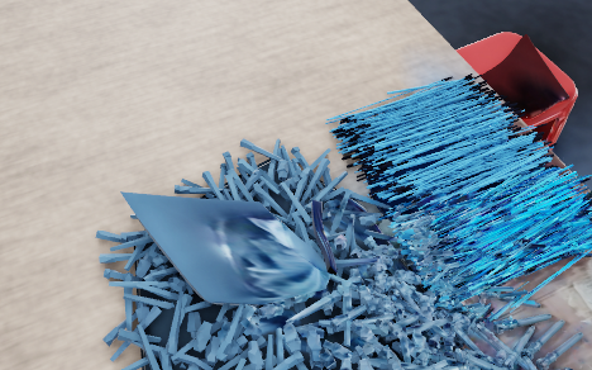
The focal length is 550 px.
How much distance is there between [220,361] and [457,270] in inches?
16.14

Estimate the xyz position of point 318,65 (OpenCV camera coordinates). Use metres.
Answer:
(0.044, -0.264, 1.215)

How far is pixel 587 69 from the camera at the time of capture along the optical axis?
2430mm

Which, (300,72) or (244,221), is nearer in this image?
(244,221)

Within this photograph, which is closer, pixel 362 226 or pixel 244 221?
pixel 244 221

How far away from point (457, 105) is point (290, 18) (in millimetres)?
450

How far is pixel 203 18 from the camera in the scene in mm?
1272

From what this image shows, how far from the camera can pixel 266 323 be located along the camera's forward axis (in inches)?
32.78

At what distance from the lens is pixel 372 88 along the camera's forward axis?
3.902ft

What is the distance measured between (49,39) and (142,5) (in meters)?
0.227

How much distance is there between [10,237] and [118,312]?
241 millimetres

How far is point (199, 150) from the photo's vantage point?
3.468 ft

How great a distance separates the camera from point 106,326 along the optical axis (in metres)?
0.849

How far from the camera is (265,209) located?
935 millimetres

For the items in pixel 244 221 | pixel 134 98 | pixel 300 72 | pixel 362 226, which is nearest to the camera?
pixel 244 221

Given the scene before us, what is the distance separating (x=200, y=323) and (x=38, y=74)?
0.671 metres

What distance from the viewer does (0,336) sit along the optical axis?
824 mm

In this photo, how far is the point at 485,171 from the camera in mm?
1037

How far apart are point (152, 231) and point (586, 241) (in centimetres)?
71.5

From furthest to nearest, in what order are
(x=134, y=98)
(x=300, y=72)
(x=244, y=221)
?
(x=300, y=72) > (x=134, y=98) > (x=244, y=221)

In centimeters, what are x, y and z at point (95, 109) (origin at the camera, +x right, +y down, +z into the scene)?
(-40.9, -15.3, 109.2)

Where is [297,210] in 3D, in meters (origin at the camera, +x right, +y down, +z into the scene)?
(-0.001, 0.043, 0.943)
